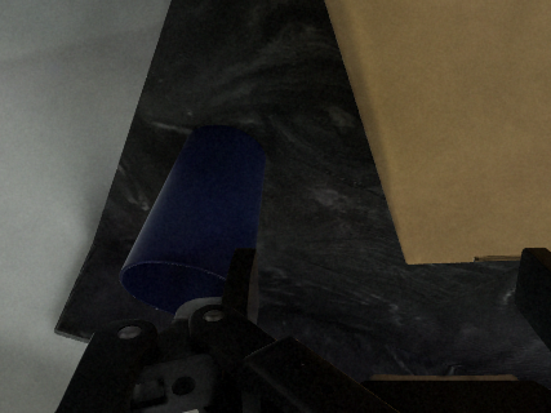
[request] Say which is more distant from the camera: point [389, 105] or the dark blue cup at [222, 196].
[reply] The dark blue cup at [222, 196]
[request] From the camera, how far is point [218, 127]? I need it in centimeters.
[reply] Roughly 34 centimeters
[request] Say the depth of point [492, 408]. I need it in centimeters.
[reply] Roughly 9 centimeters
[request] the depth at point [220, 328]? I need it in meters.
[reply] Roughly 0.11 meters
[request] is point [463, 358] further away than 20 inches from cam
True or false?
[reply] True
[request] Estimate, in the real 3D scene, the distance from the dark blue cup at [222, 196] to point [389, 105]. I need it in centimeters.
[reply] Roughly 13 centimeters
